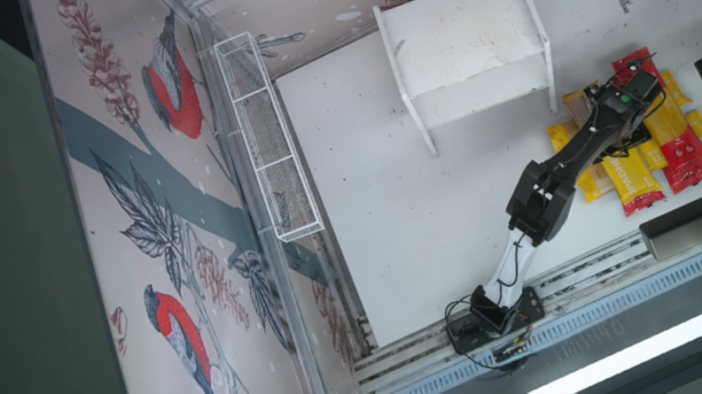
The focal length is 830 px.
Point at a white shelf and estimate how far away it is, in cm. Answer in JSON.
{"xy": [447, 39], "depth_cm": 160.2}
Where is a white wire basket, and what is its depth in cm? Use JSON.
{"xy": [300, 171], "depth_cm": 156.8}
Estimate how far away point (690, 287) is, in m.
1.686
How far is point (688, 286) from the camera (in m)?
1.687
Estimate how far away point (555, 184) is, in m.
1.415
